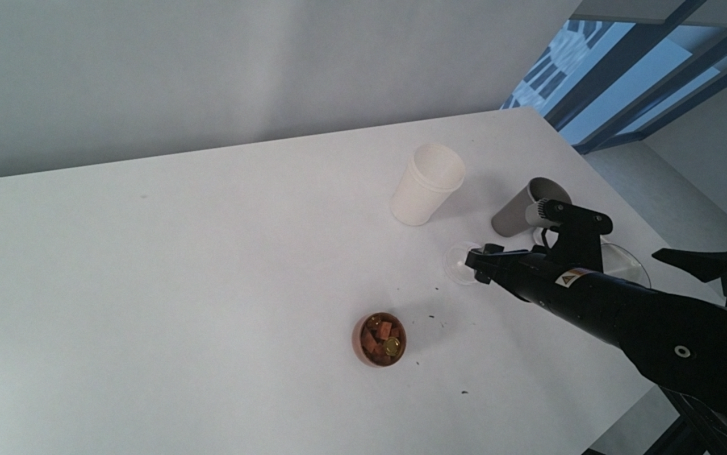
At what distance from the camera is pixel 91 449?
26.7 cm

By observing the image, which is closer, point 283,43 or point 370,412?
point 370,412

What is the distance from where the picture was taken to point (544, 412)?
36.7 centimetres

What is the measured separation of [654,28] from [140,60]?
1.828m

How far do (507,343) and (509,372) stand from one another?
0.045 m

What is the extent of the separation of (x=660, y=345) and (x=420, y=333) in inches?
11.25

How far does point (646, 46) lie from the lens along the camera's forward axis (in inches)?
39.38

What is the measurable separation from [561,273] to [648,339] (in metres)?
0.086

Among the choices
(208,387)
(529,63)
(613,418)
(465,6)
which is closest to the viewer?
(208,387)

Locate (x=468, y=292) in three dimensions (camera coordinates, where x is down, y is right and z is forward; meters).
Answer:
(0.127, 0.205, 0.440)

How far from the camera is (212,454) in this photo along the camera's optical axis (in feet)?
0.925

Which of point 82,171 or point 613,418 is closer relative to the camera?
point 613,418

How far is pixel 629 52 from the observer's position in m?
1.049

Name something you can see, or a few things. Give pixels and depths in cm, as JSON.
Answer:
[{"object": "off-white cup", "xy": [434, 168], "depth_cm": 45.5}, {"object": "reddish-brown cup", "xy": [358, 350], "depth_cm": 30.5}]

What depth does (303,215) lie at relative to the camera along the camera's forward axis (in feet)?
1.491

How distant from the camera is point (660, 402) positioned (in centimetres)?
115.5

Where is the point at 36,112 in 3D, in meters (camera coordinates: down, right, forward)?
(-0.193, -0.550, 0.377)

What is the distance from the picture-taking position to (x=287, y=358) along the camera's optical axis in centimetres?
34.1
